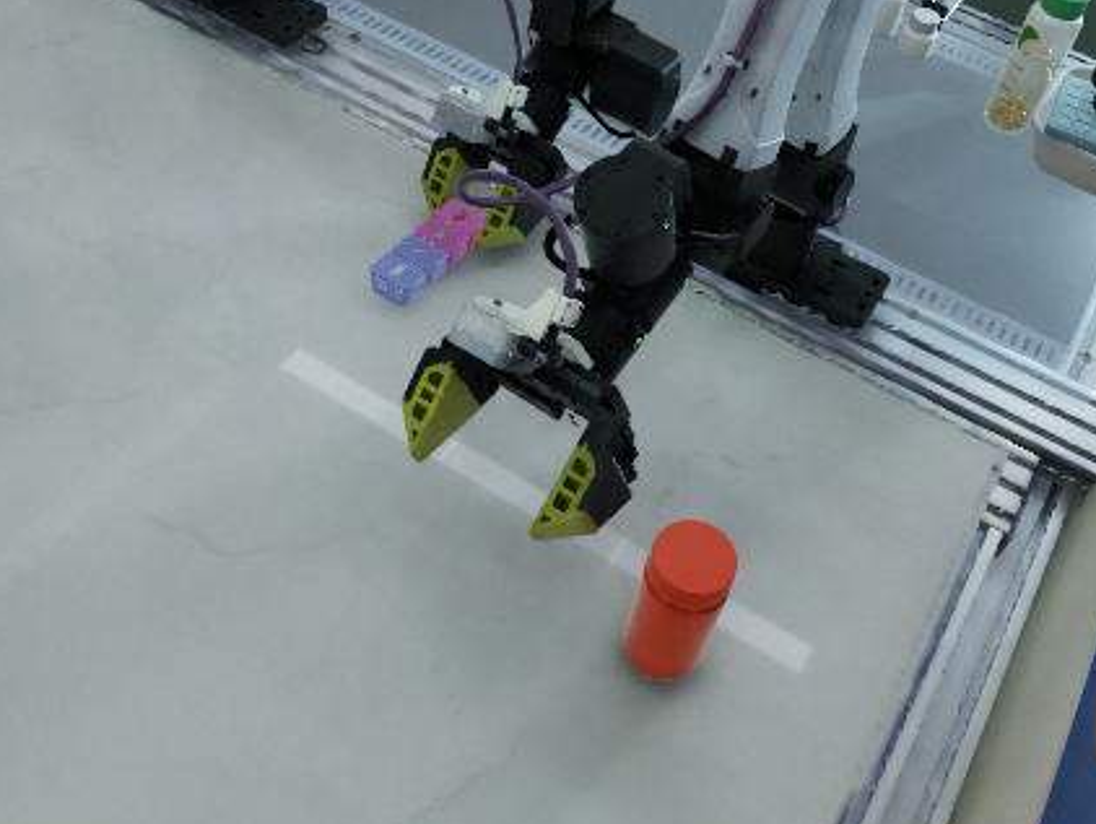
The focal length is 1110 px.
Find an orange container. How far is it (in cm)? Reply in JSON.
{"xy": [686, 552], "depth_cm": 64.4}
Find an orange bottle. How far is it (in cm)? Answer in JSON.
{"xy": [668, 630], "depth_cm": 66.0}
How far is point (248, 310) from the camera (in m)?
0.864
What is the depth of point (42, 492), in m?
0.738
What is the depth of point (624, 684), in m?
0.708
